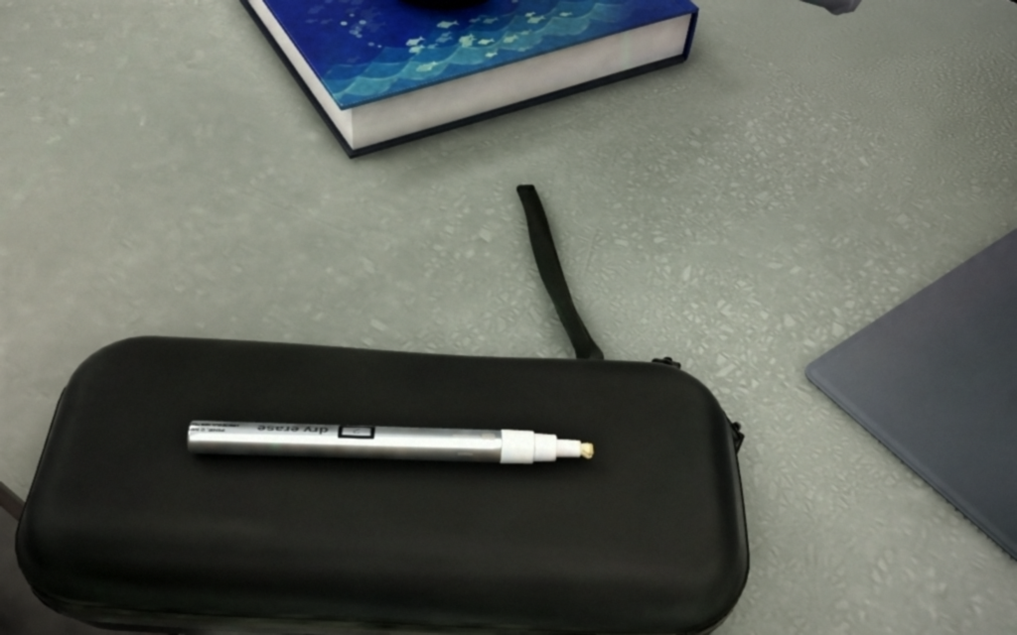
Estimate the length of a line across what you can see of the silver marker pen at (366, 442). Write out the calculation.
Actual span ≈ 12.8 cm
Edges: (187, 437), (592, 449)
Span in pixels = √((592 - 187)² + (449 - 437)²) = 405 px
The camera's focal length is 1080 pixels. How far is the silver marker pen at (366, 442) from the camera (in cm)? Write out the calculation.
Distance = focal length × actual span / span in pixels = 1080 × 12.8 / 405 = 34.1 cm
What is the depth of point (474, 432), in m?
0.345
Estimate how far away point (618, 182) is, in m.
0.532
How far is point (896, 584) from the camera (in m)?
0.393
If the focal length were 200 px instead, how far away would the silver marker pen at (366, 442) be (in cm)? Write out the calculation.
Distance = focal length × actual span / span in pixels = 200 × 12.8 / 405 = 6.3 cm
